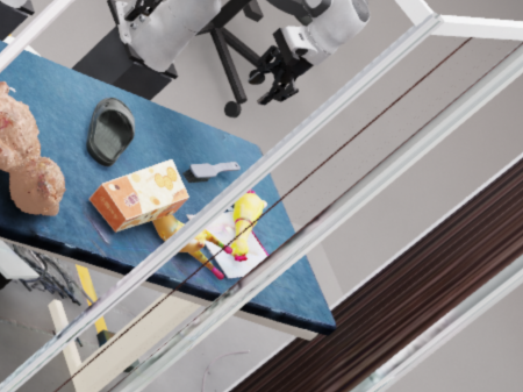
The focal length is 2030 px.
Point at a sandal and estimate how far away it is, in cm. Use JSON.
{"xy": [110, 122], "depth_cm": 471.3}
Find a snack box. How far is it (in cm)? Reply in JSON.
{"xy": [153, 193], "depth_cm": 449.1}
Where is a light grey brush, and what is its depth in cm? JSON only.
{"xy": [192, 172], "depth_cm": 483.9}
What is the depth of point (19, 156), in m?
4.165
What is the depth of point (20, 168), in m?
4.175
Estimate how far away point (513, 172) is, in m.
4.824
